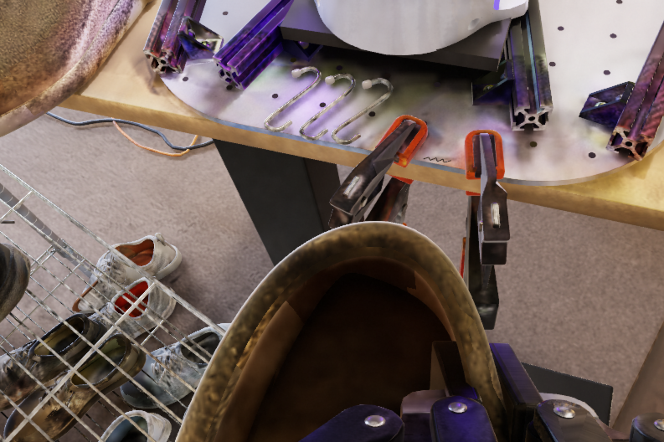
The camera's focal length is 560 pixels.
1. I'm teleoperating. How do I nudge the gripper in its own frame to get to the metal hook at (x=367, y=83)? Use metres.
It's 0.027 m left, 0.102 m up and 0.301 m forward.
